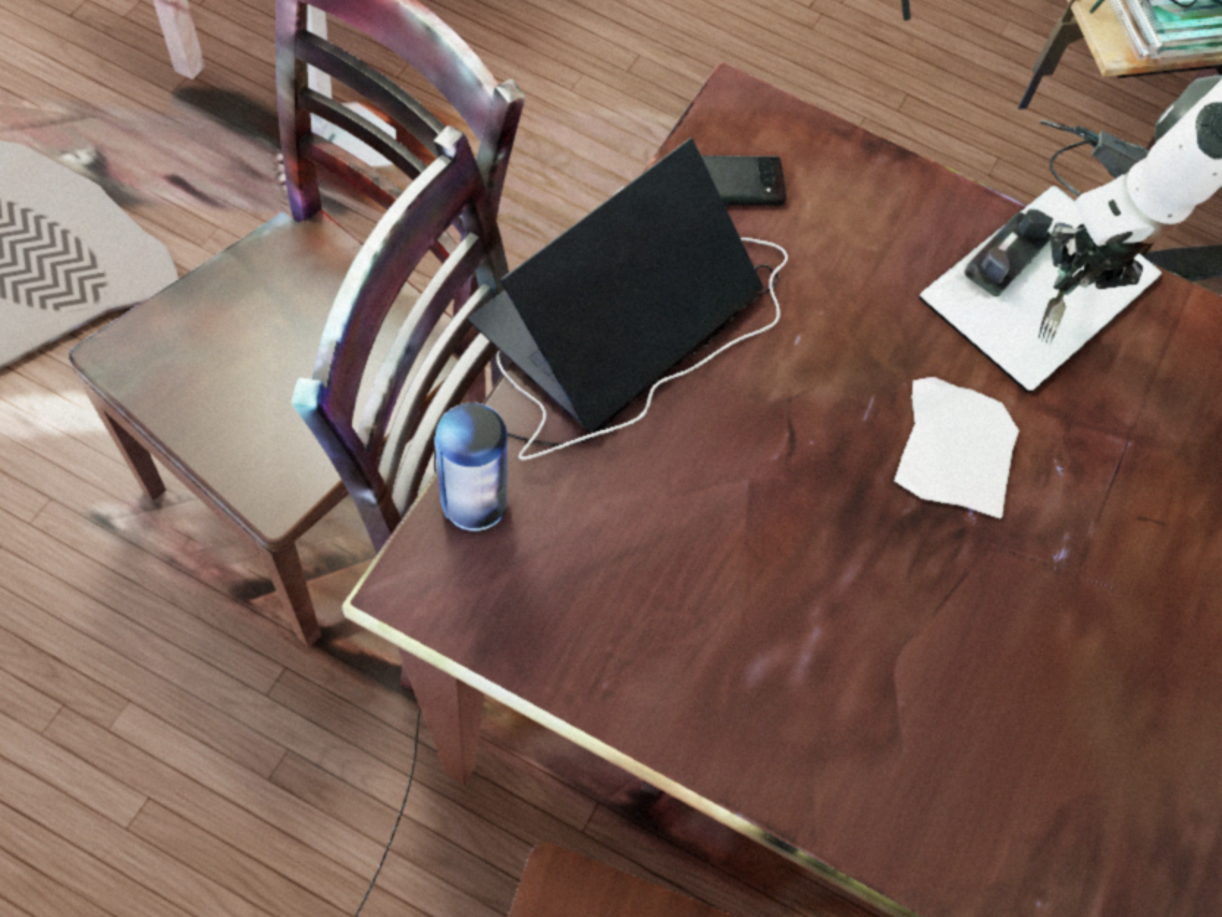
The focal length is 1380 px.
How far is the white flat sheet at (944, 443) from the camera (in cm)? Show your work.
Physical span ≈ 13.3 cm
Edge pixels: (909, 436), (1010, 456)
Apparent span = sqrt((1010 - 909)^2 + (456 - 436)^2) = 103 px
Depth = focal length * physical span / apparent span = 1380 * 13.3 / 103 = 178.2 cm
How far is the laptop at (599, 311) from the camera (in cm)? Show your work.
Physical span ≈ 33.6 cm
Edge pixels: (524, 374), (724, 207)
Apparent span = sqrt((724 - 524)^2 + (374 - 207)^2) = 261 px
Depth = focal length * physical span / apparent span = 1380 * 33.6 / 261 = 177.7 cm
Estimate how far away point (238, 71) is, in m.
2.91
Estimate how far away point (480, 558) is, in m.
1.64
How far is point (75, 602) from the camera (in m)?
2.34
